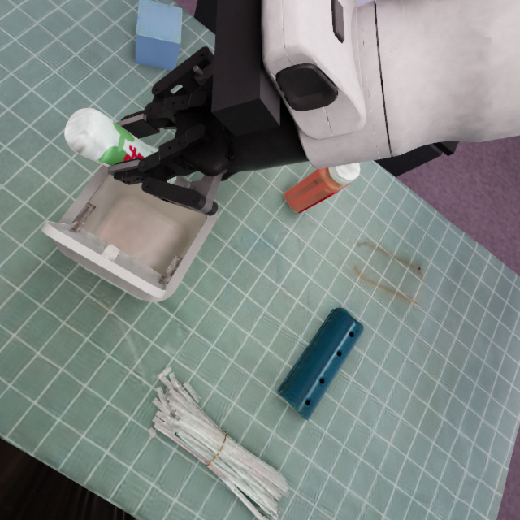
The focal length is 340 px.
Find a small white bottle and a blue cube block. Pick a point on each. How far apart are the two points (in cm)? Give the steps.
Small white bottle: at (91, 123), depth: about 25.8 cm
Blue cube block: at (156, 28), depth: about 53.8 cm
Difference across the image: about 23.7 cm
Depth difference = 53.8 - 25.8 = 28.0 cm
Straight-line distance = sqrt(difference across the image^2 + depth difference^2) = sqrt(23.7^2 + 28.0^2) = 36.7 cm
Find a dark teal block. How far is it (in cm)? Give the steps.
Position in the image: (329, 336)
Edges: (291, 406), (351, 317)
Size in the image = sqrt((351 - 291)^2 + (406 - 317)^2) = 107 px
True size: about 17.2 cm
Depth = focal length * true size / size in the image = 340 * 17.2 / 107 = 54.7 cm
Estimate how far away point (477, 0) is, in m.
0.146
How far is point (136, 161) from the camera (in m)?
0.277
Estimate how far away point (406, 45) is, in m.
0.161
